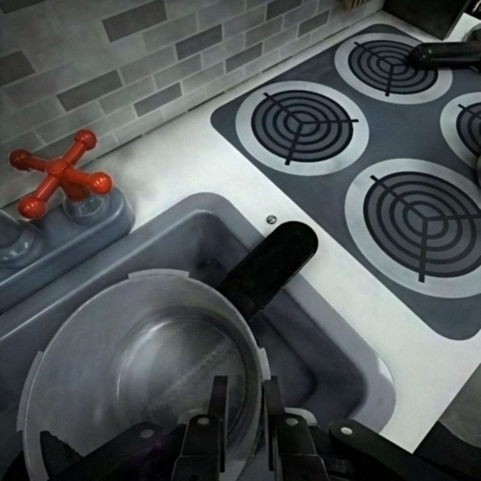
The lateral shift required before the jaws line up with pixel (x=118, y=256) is 85 mm left.
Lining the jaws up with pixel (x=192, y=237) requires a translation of 41 mm left and 85 mm up.
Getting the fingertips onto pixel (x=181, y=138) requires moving 54 mm left, 172 mm up and 92 mm forward.
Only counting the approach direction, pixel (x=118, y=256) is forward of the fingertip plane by 44 mm.
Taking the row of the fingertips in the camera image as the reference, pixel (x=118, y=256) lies above it.
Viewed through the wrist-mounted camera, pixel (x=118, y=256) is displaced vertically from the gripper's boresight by 71 mm up.
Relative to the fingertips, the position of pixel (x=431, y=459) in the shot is lower.
